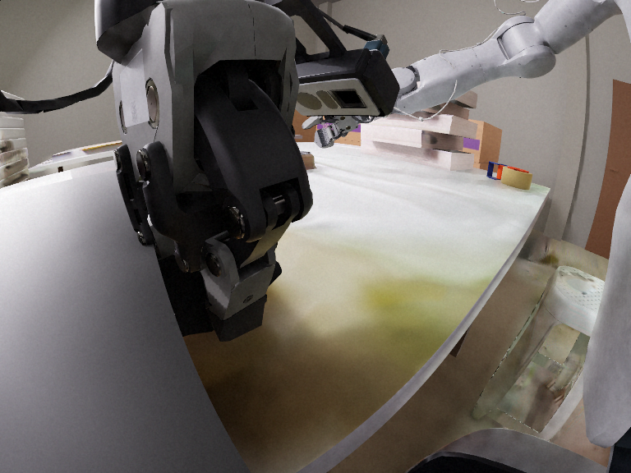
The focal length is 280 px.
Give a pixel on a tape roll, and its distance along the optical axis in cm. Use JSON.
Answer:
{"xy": [515, 176], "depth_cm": 66.5}

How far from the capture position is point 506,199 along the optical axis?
504mm

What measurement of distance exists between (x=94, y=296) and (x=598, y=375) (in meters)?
0.269

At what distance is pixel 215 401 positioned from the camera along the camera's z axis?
102mm

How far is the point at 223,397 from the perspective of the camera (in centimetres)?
10.5

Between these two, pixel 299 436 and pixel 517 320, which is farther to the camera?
pixel 517 320

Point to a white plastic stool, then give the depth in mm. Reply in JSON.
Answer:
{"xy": [560, 294], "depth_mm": 568}

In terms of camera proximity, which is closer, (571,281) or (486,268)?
(486,268)

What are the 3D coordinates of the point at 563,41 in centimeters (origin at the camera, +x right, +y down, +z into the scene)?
(44.2, -34.9, 27.6)

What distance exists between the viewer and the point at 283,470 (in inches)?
3.00

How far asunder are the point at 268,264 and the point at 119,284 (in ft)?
0.159

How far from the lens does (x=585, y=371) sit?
0.136m

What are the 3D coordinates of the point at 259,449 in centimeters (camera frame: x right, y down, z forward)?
(-2.1, 8.0, 8.3)

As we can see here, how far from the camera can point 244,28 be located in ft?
0.157

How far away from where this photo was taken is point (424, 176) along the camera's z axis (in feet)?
2.198

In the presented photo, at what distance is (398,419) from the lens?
2.676ft

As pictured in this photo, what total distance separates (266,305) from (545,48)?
2.041 feet

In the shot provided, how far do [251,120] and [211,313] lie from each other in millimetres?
74

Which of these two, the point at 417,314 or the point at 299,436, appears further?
the point at 417,314
